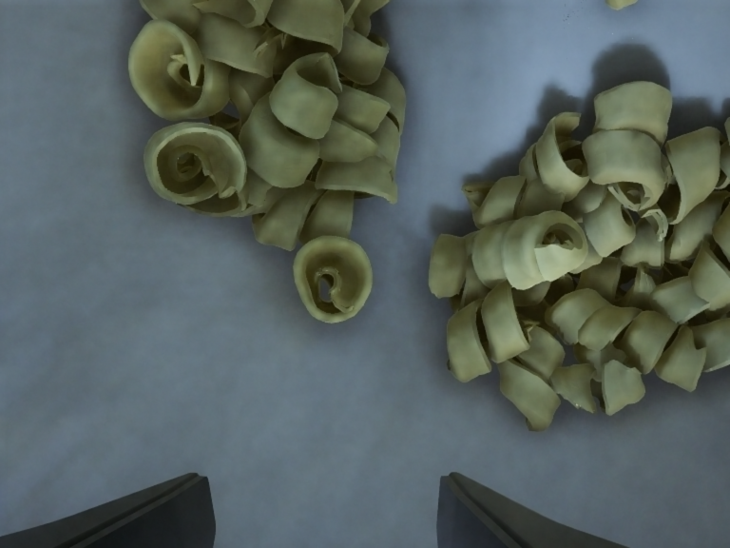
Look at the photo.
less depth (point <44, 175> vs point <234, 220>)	Point <44, 175>.
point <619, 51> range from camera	19.3 centimeters.
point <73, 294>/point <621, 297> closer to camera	Point <73, 294>.
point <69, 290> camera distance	17.4 centimeters.
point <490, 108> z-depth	20.6 centimeters.
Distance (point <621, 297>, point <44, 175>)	14.3 centimeters.
